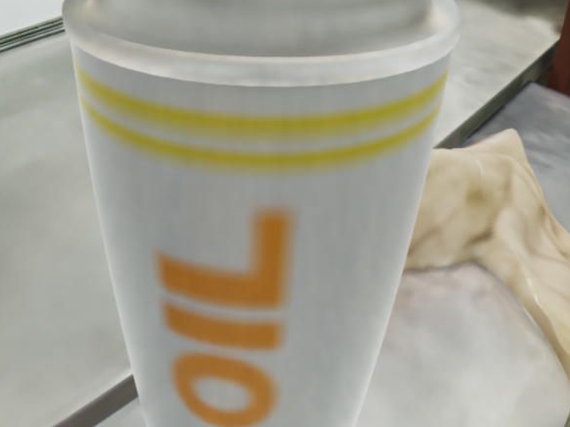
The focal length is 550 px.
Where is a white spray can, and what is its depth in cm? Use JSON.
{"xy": [255, 263], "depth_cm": 8.0}
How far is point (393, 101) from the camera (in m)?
0.070
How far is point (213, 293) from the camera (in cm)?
8.4
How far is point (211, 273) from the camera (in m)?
0.082
